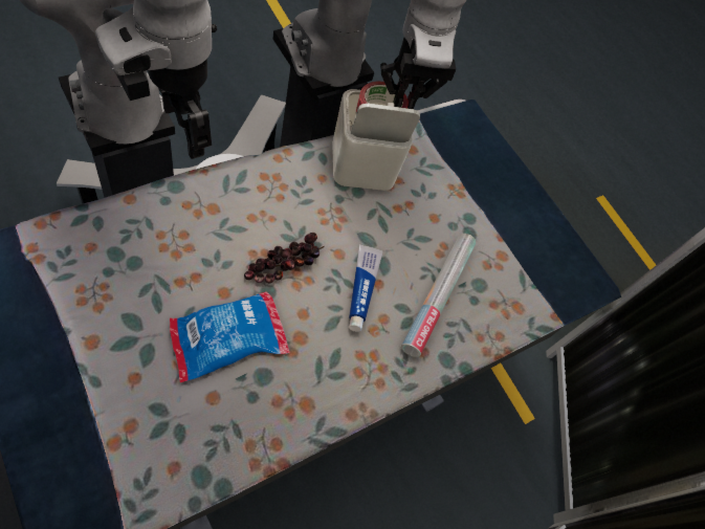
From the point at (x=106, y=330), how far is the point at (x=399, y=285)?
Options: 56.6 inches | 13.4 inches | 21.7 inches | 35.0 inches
21.7 inches

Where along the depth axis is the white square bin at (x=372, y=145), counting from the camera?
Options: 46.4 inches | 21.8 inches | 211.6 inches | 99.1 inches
46.4 inches

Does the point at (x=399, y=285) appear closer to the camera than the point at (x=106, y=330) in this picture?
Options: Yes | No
No

